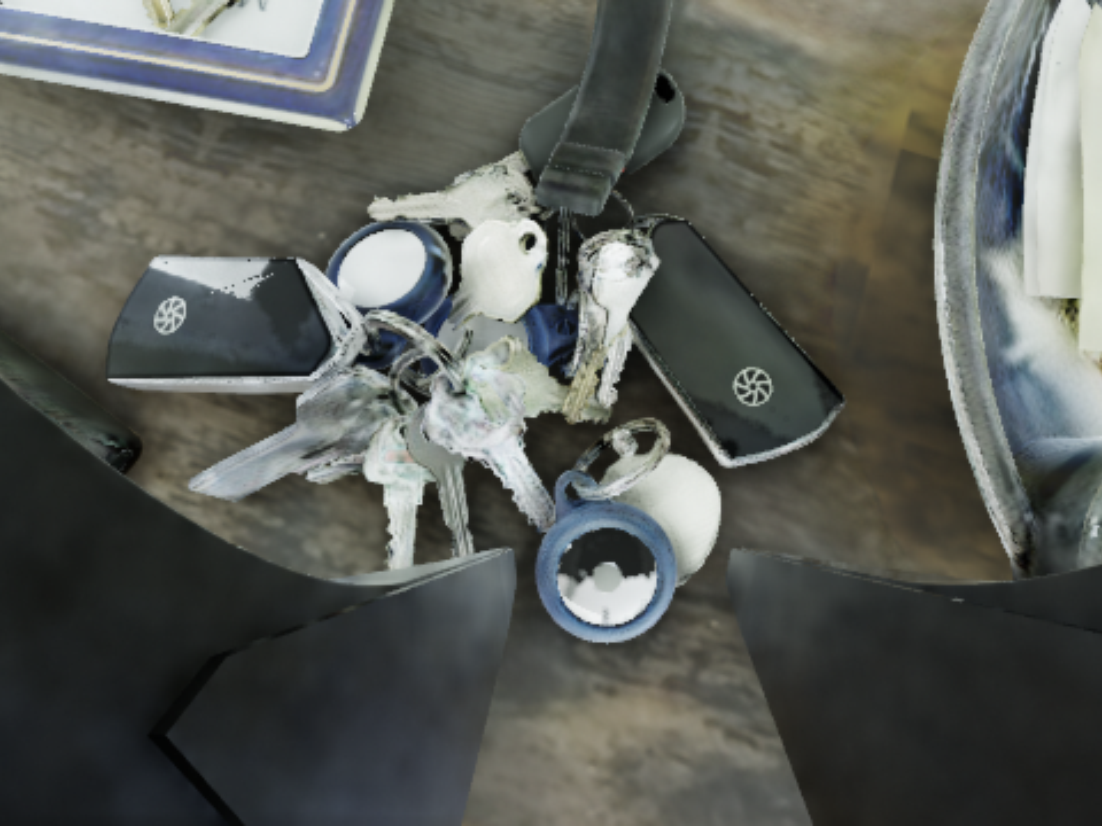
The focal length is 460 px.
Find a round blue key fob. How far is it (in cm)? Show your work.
Pixel: (634, 549)
Edges: (546, 610), (695, 461)
Size in the image = √((695 − 546)² + (610 − 461)²) = 211 px
Physical size ≈ 5.7 cm
Depth = focal length × physical size / size in the image = 460 × 5.7 / 211 = 12.4 cm
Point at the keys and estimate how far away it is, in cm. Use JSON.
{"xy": [767, 377], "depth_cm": 12.5}
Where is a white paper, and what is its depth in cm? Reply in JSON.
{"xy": [1048, 239], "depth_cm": 12.6}
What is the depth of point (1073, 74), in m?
0.129
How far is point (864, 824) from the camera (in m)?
0.063
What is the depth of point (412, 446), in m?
0.117
